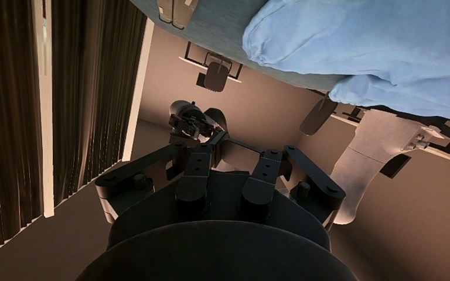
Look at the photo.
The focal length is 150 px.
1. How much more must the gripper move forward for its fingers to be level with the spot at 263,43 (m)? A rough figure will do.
0.18 m
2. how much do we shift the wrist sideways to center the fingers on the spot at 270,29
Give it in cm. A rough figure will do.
7 cm to the right
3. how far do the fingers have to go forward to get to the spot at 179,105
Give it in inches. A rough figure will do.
13 in
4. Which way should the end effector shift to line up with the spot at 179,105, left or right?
left
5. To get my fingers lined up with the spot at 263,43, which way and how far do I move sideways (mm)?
71 mm to the right
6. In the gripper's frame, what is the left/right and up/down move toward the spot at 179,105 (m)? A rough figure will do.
0.14 m to the left, 0.02 m down
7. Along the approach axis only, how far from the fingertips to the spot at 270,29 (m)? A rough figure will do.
0.12 m
